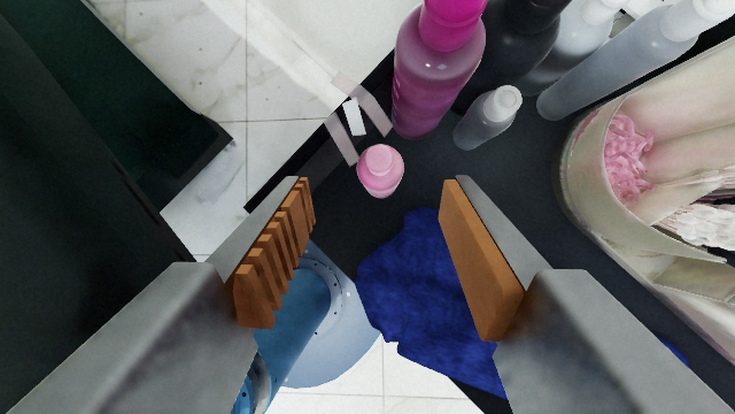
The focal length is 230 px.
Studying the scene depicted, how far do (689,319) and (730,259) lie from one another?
12.1 cm

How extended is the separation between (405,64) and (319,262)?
2.156ft

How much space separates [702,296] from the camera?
18.6 cm

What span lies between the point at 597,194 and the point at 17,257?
0.570 m

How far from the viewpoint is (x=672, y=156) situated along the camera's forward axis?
0.178 meters

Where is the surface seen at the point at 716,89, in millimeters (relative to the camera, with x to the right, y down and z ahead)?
(222, -75, 147)

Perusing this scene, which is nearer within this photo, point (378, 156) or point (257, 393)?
point (378, 156)

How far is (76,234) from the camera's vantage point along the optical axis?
25.0 cm

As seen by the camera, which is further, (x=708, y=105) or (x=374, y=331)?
(x=374, y=331)

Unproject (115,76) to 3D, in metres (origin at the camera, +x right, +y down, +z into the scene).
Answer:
(-0.864, -0.447, 0.792)

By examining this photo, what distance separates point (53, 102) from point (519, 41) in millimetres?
583

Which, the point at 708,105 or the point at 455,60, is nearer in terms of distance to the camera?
the point at 455,60

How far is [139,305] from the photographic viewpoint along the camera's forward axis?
1.10 inches

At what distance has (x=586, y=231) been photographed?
0.750 feet

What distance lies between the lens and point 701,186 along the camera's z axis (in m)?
0.161

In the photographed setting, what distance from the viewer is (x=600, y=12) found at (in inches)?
6.09

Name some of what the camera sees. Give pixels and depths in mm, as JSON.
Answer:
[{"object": "beige organizer", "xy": [695, 133], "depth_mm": 170}, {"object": "translucent bottle", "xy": [635, 47], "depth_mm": 147}, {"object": "purple bottle", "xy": [418, 98], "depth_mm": 156}]

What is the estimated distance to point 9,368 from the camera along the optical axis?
0.799ft
